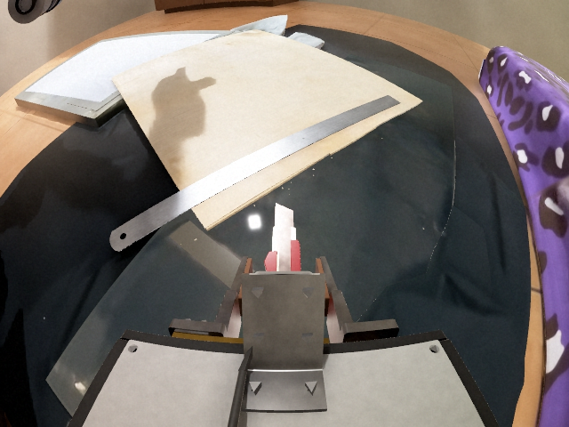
### camera to the red utility knife at column 284, row 253 distance pls
Roughly is fine.
~21 cm.

### camera to the white board at column 81, row 85 distance pls
Roughly is fine.
~46 cm.

### camera to the silver metal ruler at column 151, row 216 distance pls
Roughly is fine.
~23 cm.

### camera to the point at column 13, row 198 distance pls
Roughly is fine.
~27 cm.

### camera to the light plywood board at column 246, row 109 distance pls
Roughly is fine.
~33 cm.

